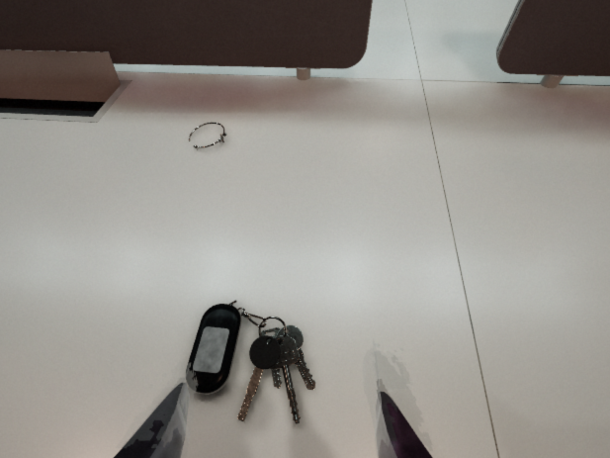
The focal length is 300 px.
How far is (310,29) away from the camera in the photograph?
454mm

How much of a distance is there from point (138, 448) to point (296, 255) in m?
0.240

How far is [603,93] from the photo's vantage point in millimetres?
469

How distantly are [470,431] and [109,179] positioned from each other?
0.464 meters

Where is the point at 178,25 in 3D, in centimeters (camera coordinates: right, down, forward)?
(-19.9, -32.0, 47.1)

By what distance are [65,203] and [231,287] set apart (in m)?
0.249

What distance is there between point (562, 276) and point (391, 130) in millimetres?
265

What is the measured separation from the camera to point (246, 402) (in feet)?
0.771

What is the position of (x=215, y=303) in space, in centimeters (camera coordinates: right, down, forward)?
(-8.6, 7.1, 28.7)

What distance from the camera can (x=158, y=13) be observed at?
1.509ft

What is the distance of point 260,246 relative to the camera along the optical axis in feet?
1.060

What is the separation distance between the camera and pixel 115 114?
1.557 ft

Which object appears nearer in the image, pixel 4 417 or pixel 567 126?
pixel 4 417

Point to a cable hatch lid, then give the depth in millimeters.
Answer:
[58, 83], 537 millimeters

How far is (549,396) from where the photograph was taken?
0.236 metres

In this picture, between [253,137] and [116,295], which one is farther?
[253,137]

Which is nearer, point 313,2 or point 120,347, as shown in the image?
point 120,347

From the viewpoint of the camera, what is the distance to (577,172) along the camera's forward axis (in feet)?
1.223
